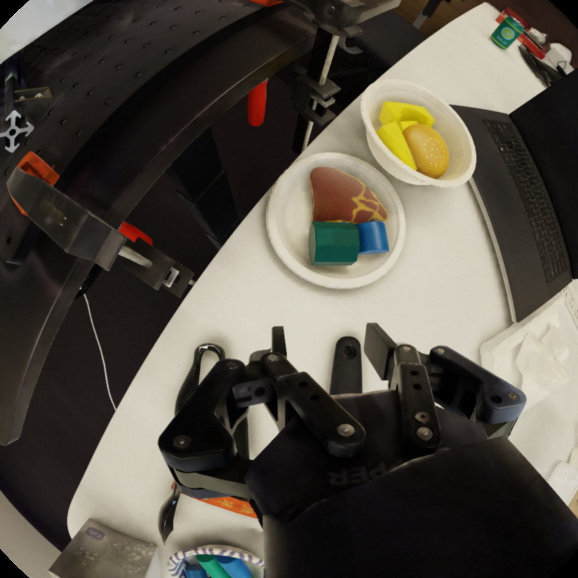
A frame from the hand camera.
Of the paper napkin at (539, 363) and point (185, 17), which has the smaller depth?
point (185, 17)

what depth is point (465, 176) at
[inches] Round it. Leave out the unit.
9

Estimate the distance that separates the paper napkin at (539, 363) and the green eight-sided block at (335, 247). [inches] Round it. Leave out the unit.
14

Checking: how far is point (245, 227) from point (465, 176) (inches)? Round it. Leave out the unit.
10

